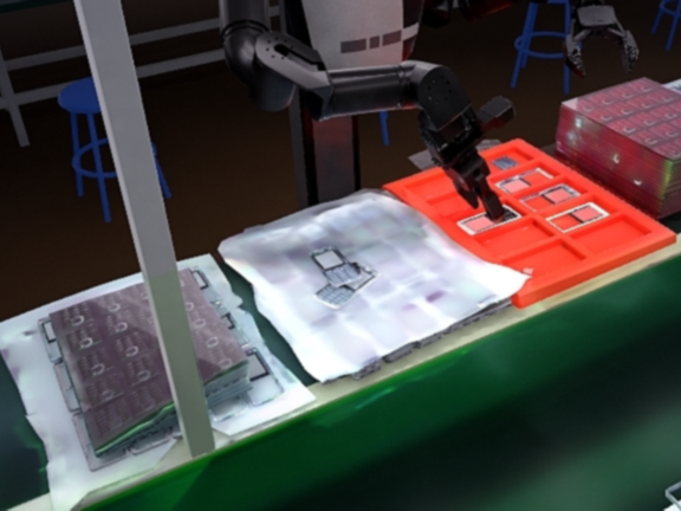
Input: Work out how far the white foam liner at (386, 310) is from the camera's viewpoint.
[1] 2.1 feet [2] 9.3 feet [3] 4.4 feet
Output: 3
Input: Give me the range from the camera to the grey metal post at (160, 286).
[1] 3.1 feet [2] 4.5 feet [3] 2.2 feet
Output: 1
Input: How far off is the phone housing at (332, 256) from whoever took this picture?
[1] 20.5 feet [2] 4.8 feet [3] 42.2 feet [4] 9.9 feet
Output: 2
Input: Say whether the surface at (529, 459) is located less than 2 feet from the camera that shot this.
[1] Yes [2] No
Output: 2
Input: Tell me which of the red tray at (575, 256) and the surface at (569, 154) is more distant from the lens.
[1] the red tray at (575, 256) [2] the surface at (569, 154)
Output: 2
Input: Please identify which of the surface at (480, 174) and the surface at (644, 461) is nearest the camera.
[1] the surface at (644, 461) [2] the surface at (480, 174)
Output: 1
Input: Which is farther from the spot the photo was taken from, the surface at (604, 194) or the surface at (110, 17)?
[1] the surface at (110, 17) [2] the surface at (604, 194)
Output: 2
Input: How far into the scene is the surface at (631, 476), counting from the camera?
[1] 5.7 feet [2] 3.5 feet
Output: 2
